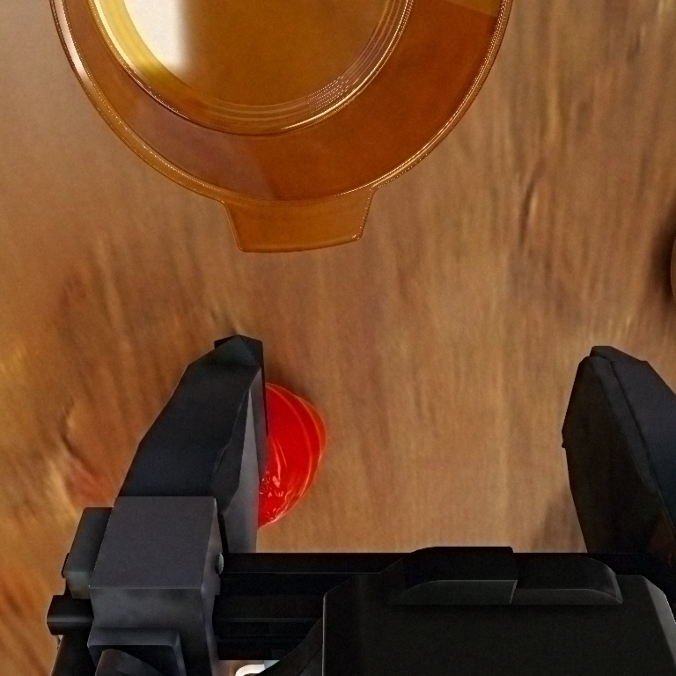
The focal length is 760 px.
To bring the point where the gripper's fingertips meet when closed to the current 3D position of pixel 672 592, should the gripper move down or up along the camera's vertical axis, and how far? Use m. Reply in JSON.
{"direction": "down", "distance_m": 0.023}

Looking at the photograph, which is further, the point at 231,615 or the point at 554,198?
the point at 554,198

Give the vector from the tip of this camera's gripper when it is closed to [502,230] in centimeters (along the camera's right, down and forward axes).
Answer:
(3.4, -4.0, 8.7)

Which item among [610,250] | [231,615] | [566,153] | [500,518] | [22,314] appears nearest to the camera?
[231,615]

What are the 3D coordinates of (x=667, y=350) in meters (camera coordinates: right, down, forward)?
(0.115, 0.004, 0.265)

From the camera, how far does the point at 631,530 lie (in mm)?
104

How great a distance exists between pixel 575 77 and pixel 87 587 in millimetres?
175

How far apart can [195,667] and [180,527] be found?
17 millimetres

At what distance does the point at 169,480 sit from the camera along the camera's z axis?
100 mm

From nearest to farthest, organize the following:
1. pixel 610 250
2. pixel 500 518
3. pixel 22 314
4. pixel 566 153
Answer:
1. pixel 22 314
2. pixel 566 153
3. pixel 610 250
4. pixel 500 518

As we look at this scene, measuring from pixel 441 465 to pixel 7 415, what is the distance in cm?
13.9

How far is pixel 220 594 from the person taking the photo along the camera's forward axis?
0.10 metres

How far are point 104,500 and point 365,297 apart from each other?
9.9 cm

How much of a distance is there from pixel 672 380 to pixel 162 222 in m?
0.19

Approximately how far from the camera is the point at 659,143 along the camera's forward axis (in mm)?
220

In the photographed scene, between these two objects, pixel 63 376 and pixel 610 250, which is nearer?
pixel 63 376

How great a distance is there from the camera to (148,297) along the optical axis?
19.9 cm

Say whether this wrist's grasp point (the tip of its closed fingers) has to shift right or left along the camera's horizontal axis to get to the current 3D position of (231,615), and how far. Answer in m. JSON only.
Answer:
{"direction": "left", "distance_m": 0.026}

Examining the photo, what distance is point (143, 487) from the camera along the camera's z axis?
0.324ft

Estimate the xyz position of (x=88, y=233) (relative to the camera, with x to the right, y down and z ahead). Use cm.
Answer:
(-6.1, -2.6, 18.6)

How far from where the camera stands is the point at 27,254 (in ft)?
0.61

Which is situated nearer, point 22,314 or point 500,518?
point 22,314

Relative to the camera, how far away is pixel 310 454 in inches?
7.82

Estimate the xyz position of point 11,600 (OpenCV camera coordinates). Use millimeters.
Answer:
(-102, 83, 239)

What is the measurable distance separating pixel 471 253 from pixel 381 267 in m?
0.03

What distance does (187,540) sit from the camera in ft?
0.29

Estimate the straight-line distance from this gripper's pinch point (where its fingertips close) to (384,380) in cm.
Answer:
10.3
